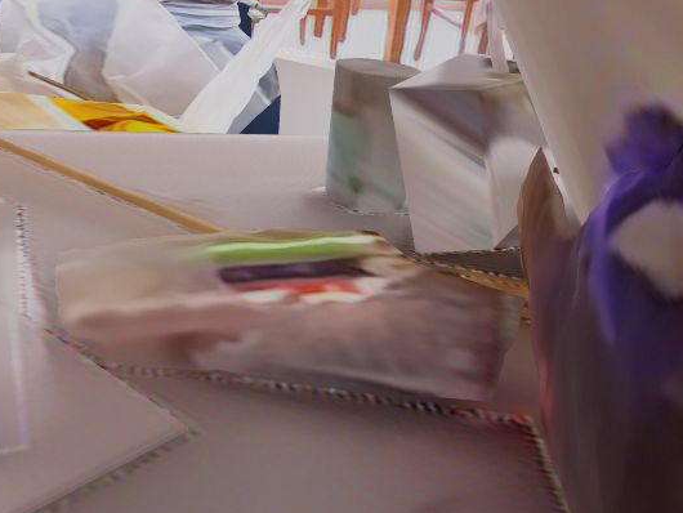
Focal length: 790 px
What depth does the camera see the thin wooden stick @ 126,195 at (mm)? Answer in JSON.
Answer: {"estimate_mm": 387}
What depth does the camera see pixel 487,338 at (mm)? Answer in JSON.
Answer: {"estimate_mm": 278}
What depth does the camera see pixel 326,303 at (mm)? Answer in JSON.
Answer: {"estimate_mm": 287}
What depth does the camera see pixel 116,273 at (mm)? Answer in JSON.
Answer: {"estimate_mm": 296}
